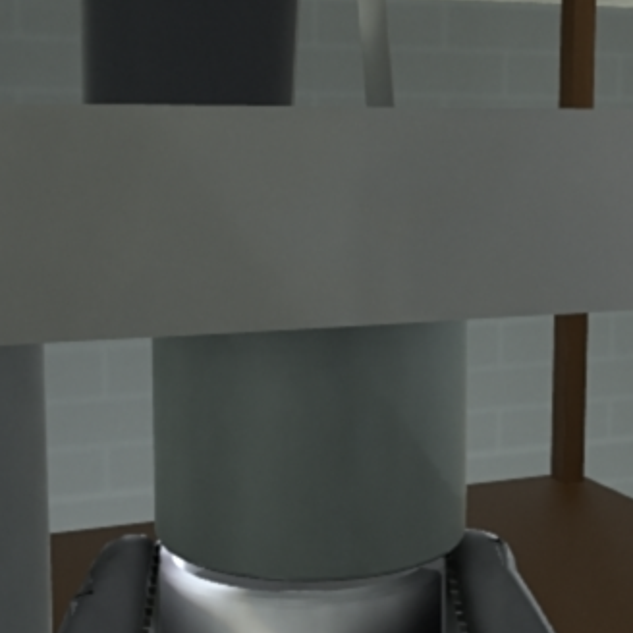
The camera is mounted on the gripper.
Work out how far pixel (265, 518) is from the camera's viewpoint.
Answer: Seen from the camera, pixel (265, 518) lies at a depth of 89 millimeters.
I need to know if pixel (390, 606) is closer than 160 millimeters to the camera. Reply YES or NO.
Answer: YES
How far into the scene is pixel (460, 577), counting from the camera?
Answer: Pixel (460, 577) is at a depth of 95 millimeters.
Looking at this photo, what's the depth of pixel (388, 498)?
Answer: Pixel (388, 498) sits 90 millimeters from the camera.
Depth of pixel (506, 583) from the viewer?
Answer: Pixel (506, 583) has a depth from the camera of 94 millimeters.
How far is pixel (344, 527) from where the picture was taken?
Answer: From where the picture was taken, pixel (344, 527) is about 89 millimeters away.
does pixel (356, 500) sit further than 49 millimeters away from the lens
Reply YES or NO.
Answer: YES
